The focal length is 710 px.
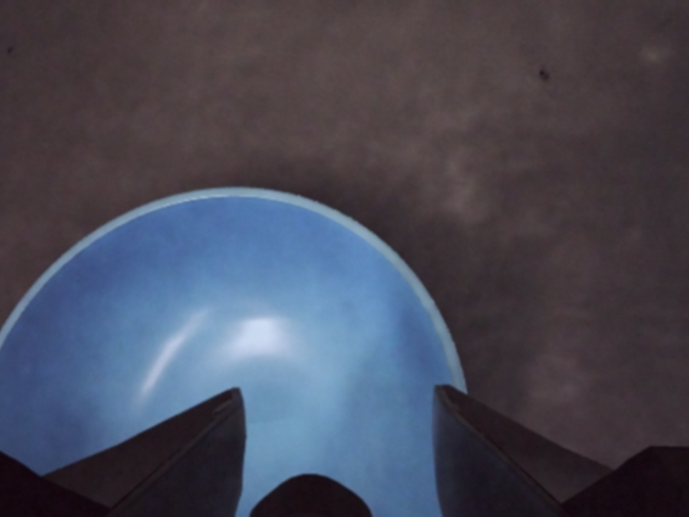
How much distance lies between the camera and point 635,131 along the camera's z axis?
24.2 cm

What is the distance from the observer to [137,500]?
7.7 cm

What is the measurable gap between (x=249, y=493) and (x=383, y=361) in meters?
0.060

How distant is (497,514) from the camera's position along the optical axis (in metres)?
0.088

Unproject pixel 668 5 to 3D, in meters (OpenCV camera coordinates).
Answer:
(0.117, -0.092, 0.256)

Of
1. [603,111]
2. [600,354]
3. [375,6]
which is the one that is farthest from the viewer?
[375,6]

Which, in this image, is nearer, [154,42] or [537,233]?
[537,233]

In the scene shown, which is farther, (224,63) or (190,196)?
(224,63)

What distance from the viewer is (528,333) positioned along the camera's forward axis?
0.741 ft

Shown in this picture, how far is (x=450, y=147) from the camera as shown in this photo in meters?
0.253

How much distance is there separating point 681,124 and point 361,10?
126 millimetres

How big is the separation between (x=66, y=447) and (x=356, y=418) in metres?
0.088

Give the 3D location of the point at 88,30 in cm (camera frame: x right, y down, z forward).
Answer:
(-10.9, -9.7, 30.2)

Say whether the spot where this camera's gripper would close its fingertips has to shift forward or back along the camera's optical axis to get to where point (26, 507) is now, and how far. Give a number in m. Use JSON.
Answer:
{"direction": "back", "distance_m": 0.071}

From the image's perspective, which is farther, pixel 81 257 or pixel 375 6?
pixel 375 6

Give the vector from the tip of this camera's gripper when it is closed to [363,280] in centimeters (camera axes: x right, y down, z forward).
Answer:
(0.7, -2.2, 7.7)

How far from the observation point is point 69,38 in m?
0.302

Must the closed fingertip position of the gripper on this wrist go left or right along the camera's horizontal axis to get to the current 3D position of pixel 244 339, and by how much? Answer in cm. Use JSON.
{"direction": "left", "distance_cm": 3.2}

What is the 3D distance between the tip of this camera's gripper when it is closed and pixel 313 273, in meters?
0.093

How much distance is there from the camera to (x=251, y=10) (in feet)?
0.950

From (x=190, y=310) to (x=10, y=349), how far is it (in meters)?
0.056

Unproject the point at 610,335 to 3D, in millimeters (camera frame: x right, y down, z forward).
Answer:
(83, 24, 221)

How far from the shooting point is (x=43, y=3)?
0.312 metres

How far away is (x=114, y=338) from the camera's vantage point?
0.738 feet

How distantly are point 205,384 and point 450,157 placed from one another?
0.377 ft

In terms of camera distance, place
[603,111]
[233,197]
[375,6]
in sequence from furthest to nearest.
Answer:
[375,6]
[603,111]
[233,197]

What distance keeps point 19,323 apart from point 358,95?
0.467 feet
